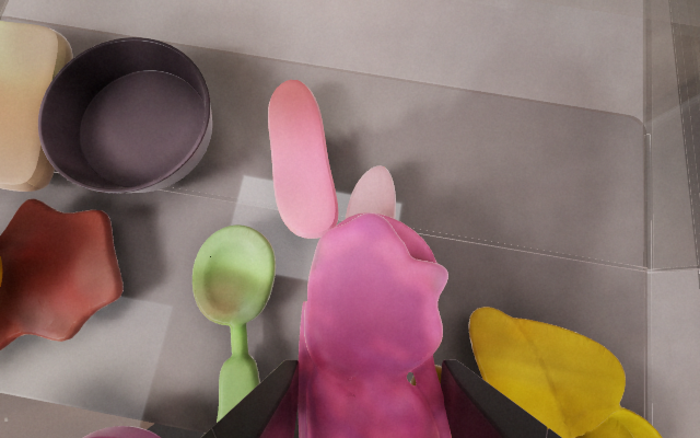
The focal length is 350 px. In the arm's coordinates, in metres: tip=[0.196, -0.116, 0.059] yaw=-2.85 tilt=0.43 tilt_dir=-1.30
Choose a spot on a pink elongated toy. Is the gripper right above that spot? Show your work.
Pink elongated toy: at (306, 174)
Where the gripper would land: (362, 356)
Error right in the image ≈ -0.022 m
Error up in the image ≈ 0.071 m
Image right, in the arm's axes = (cos(yaw), sin(yaw)) = (cos(-2.85), sin(-2.85)) = (-0.958, -0.287)
Image up, in the arm's axes = (-sin(yaw), cos(yaw)) = (0.287, -0.958)
Move = error right * image right + error up * image up = -0.022 * (-0.958, -0.287) + 0.071 * (0.287, -0.958) = (0.041, -0.062) m
Goal = tip + move = (0.196, -0.116) + (0.041, -0.062) = (0.237, -0.178) m
Length of the move = sqrt(0.041^2 + (-0.062)^2) = 0.074 m
Lined up (within 0.02 m)? 0.074 >= 0.02, so no
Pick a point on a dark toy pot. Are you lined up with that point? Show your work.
Dark toy pot: at (107, 142)
Where the gripper would land: (362, 356)
Error right in the image ≈ -0.109 m
Error up in the image ≈ 0.088 m
Image right, in the arm's axes = (cos(yaw), sin(yaw)) = (cos(-2.85), sin(-2.85)) = (-0.958, -0.287)
Image up, in the arm's axes = (-sin(yaw), cos(yaw)) = (0.287, -0.958)
Move = error right * image right + error up * image up = -0.109 * (-0.958, -0.287) + 0.088 * (0.287, -0.958) = (0.130, -0.053) m
Goal = tip + move = (0.196, -0.116) + (0.130, -0.053) = (0.326, -0.169) m
Length of the move = sqrt(0.130^2 + (-0.053)^2) = 0.140 m
Lined up (within 0.02 m)? 0.140 >= 0.02, so no
